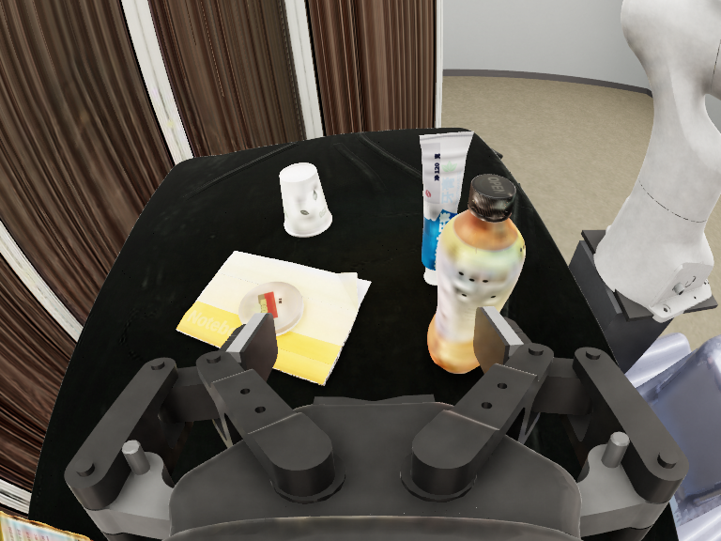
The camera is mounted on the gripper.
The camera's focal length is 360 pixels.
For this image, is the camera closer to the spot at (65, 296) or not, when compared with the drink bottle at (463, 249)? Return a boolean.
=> False
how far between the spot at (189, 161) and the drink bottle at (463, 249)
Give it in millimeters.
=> Roughly 740 mm.
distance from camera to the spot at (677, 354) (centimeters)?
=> Roughly 65.5 cm.
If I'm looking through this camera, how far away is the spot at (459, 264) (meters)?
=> Roughly 0.241 m.
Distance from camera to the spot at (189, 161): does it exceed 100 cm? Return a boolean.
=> False
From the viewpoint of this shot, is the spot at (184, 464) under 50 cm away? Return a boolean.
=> True
